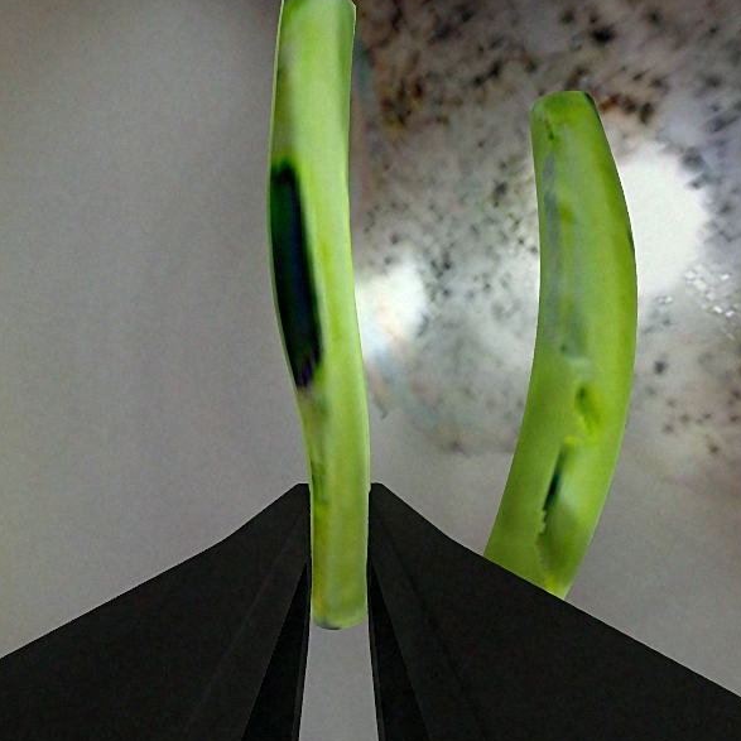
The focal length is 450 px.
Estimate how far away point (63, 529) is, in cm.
7.7
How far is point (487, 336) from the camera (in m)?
0.118
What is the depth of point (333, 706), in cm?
9.4
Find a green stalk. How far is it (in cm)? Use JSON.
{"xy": [307, 277], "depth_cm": 6.5}
